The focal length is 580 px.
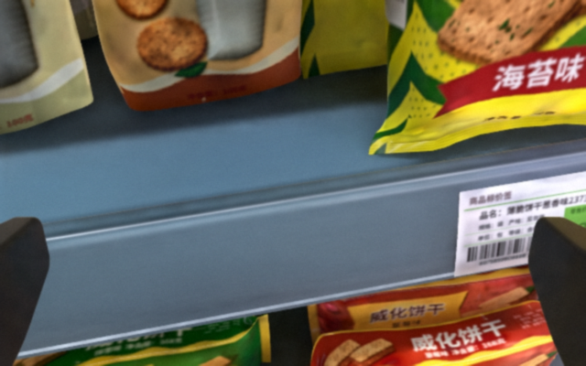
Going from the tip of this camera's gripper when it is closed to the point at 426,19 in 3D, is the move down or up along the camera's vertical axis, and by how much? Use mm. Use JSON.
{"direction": "up", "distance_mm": 64}

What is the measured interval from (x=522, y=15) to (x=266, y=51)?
0.102 metres

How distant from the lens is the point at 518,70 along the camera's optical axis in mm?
200

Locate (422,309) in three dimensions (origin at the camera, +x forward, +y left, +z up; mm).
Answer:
(424, -94, -92)

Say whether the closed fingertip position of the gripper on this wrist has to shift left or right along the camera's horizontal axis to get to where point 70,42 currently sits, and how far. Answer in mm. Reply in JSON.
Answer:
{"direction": "left", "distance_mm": 86}

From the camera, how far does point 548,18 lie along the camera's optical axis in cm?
18.8

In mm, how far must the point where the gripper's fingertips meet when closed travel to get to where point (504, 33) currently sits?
124

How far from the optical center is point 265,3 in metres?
0.229

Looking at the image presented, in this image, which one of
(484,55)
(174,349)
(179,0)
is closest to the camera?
(484,55)

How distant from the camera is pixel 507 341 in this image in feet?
1.258

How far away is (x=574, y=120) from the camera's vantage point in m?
0.227

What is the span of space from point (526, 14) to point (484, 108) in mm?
35

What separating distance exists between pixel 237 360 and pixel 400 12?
0.902ft

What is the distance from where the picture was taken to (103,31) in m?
0.226

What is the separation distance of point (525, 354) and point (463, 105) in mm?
243

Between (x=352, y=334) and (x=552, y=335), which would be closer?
(x=552, y=335)

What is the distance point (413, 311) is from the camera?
0.423 meters

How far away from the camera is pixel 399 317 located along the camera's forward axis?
42.5 cm

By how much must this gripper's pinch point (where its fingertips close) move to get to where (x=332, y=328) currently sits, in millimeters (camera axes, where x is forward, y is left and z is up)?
(314, -29, -93)

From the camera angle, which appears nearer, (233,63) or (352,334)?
(233,63)

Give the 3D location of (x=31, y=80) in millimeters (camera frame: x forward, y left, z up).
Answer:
(229, 102, 40)

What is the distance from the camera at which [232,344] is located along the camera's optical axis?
38.5cm

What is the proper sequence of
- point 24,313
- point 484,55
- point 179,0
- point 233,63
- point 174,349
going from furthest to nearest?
point 174,349 → point 233,63 → point 179,0 → point 484,55 → point 24,313

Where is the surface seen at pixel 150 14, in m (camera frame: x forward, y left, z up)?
(0.220, 0.054, 0.064)

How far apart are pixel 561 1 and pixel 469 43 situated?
3.1 centimetres

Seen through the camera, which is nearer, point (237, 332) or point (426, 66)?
point (426, 66)

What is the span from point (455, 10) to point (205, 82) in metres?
0.111
